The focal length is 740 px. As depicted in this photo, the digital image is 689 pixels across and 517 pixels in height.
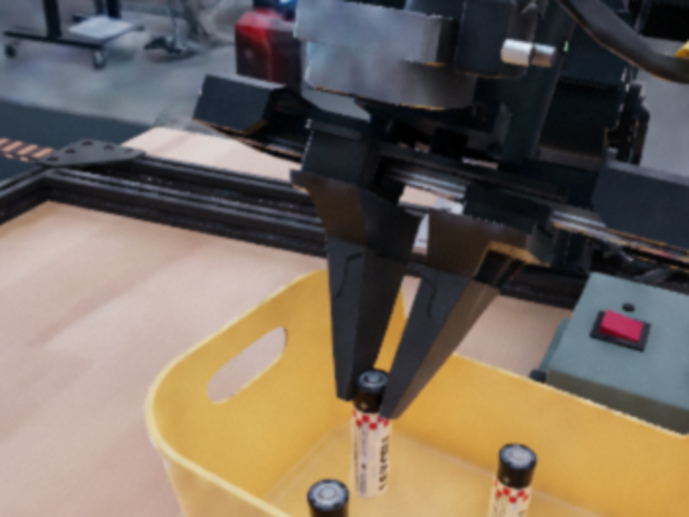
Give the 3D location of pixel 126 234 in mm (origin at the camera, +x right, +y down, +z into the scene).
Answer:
(-150, -17, 529)

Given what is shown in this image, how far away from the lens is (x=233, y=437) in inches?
11.44

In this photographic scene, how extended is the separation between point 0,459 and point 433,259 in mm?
220

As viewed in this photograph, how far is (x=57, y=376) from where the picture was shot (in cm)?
38.5

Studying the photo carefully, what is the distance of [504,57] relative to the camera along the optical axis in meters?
0.176

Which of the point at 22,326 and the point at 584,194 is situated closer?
the point at 584,194

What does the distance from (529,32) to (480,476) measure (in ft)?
0.674

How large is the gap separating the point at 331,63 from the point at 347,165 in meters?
0.059

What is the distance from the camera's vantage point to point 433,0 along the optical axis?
0.765ft

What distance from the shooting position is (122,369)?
0.392 meters

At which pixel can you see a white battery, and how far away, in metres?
(372, 461), 0.263 metres

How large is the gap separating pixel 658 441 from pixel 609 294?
13.2 cm

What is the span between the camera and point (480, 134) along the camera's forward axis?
0.223m

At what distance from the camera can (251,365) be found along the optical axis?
39.7 centimetres

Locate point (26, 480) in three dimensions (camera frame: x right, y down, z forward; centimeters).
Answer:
(-13.3, 9.3, 32.2)

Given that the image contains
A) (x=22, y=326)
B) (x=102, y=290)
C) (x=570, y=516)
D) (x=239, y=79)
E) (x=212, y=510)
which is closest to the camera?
(x=212, y=510)

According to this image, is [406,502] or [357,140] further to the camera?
[406,502]

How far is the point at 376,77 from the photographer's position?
0.186 metres
